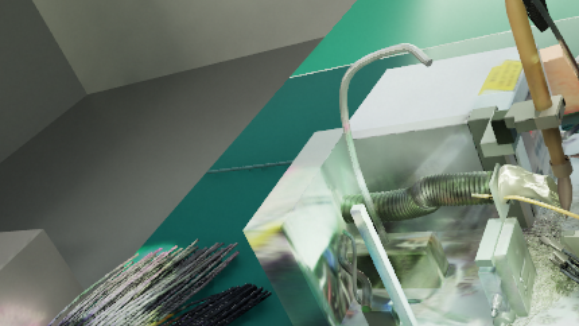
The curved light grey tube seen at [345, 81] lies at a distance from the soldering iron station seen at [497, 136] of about 6.7 inches.
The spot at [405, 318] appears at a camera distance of 30.9 inches.
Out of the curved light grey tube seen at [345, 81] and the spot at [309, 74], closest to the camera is the curved light grey tube seen at [345, 81].
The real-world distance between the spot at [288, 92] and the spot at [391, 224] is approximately 29.9 inches.
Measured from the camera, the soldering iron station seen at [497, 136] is 29.1 inches away.
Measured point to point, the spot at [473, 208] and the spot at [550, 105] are 9.3 inches apart.
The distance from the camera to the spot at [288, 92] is 65.8 inches.
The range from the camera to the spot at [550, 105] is 27.0 inches.
